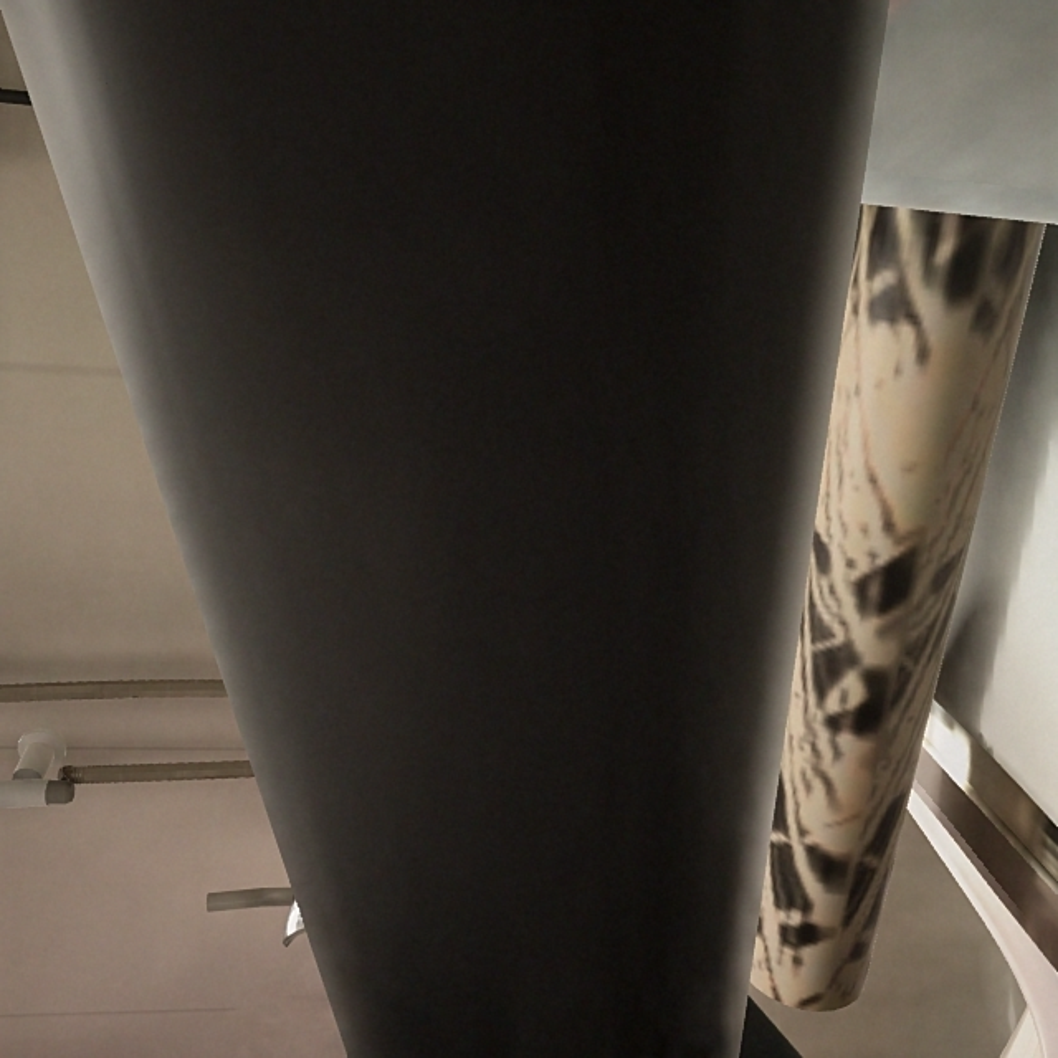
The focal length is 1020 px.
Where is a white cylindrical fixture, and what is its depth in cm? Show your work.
Position in the image: (40, 751)
Edge pixels: (18, 752), (62, 760)
Span in pixels = sqrt((62 - 18)**2 + (760 - 752)**2) = 45 px
Physical span ~ 3.4 cm
Depth = focal length * physical span / span in pixels = 1020 * 3.4 / 45 = 77.1 cm
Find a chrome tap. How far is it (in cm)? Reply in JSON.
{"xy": [293, 929], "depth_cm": 75.8}
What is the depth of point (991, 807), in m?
0.336
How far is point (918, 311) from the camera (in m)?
0.253
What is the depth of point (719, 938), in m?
0.043
